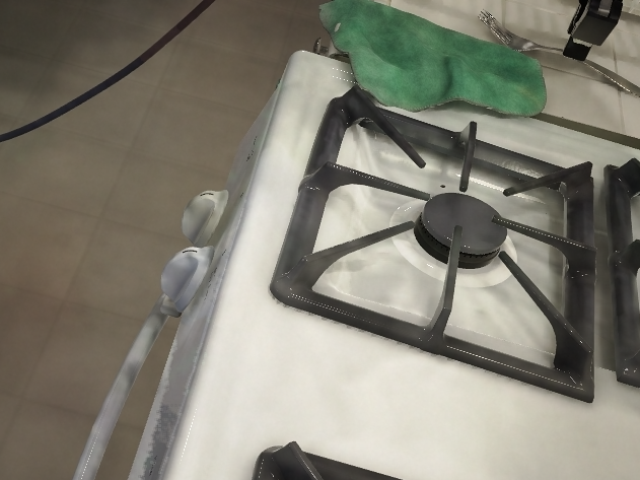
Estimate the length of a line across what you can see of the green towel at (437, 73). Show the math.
True size ~ 19.7 cm
Opposite edges: (329, 36), (542, 110)
Size in pixels = sqrt((542 - 329)**2 + (110 - 36)**2) = 225 px
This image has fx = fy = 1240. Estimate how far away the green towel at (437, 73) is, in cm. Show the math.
Depth = focal length * true size / size in pixels = 1240 * 19.7 / 225 = 108.6 cm
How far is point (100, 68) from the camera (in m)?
2.617
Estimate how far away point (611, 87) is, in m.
1.144
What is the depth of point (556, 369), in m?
0.845
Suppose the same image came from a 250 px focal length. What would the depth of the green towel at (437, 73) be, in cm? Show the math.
Depth = focal length * true size / size in pixels = 250 * 19.7 / 225 = 21.9 cm
